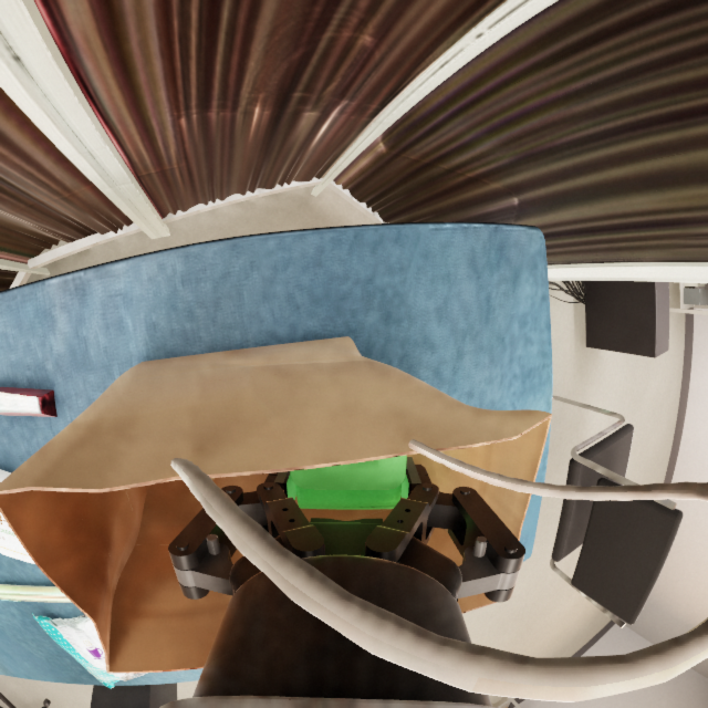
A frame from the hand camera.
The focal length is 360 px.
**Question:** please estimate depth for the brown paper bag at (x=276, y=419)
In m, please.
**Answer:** 0.137 meters

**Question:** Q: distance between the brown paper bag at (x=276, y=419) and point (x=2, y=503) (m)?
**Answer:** 0.107 meters

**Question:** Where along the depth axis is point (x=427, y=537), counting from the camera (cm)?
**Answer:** 15.4 centimeters

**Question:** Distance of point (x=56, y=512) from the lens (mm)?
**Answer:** 95 millimeters

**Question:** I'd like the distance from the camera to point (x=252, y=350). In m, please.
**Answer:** 0.325 meters

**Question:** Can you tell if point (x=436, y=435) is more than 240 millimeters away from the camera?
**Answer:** no

